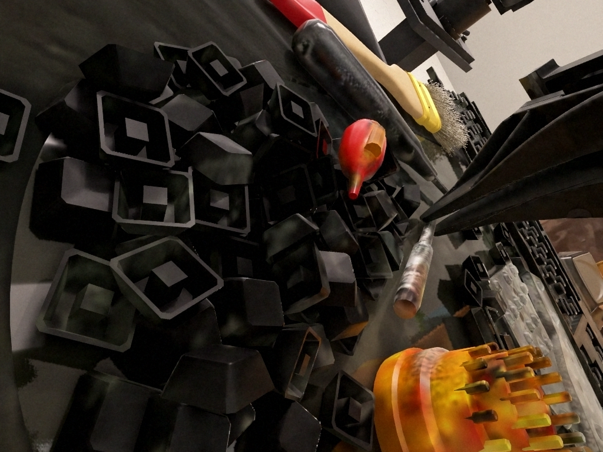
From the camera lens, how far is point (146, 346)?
87 millimetres

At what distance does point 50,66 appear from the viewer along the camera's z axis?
0.11 metres

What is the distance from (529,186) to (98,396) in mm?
216

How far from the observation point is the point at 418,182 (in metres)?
0.28

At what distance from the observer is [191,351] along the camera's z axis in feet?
0.28

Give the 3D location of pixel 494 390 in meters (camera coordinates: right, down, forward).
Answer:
(0.058, 0.050, 0.121)

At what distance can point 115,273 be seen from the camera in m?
0.08

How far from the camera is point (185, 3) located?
0.17 meters

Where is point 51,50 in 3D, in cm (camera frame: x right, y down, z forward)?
(-6.9, -4.9, 11.1)

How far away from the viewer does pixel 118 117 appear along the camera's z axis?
0.335 feet

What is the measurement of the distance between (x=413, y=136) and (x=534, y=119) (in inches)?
2.59

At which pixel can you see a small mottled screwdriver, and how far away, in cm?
(420,256), 19.2 cm

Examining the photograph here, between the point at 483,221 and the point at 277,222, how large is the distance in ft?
0.44

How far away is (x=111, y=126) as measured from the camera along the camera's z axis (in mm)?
102

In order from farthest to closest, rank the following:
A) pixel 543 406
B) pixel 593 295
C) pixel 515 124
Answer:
1. pixel 593 295
2. pixel 515 124
3. pixel 543 406

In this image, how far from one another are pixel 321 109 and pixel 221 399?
6.82 inches

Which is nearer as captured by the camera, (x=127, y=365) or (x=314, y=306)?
(x=127, y=365)

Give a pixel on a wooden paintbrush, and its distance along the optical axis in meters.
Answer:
[426, 110], 0.325 meters

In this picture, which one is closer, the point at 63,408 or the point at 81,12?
the point at 63,408
